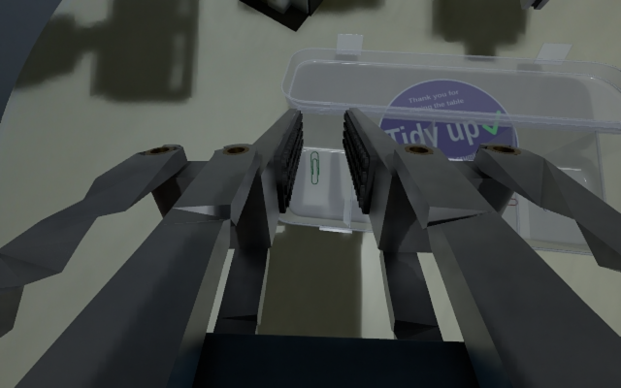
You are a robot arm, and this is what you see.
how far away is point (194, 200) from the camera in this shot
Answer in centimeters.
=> 3.3 cm.
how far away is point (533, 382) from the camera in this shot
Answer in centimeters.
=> 1.4 cm.
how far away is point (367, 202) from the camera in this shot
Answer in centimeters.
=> 6.9 cm.
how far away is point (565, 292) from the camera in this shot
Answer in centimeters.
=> 1.9 cm.
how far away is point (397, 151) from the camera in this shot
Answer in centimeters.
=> 4.9 cm.
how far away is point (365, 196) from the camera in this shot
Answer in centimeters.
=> 6.8 cm.
